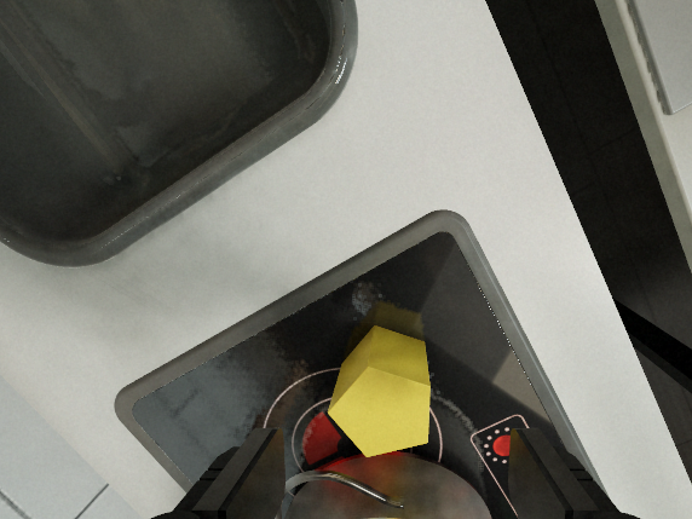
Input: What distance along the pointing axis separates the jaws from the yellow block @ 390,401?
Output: 38 millimetres.
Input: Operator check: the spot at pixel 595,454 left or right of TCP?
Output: Right.
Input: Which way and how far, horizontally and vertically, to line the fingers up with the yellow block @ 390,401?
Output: 3 millimetres to the left / 2 millimetres up.
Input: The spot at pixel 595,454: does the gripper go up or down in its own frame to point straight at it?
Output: Down.
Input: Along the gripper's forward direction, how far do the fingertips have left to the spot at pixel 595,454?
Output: 90 millimetres.
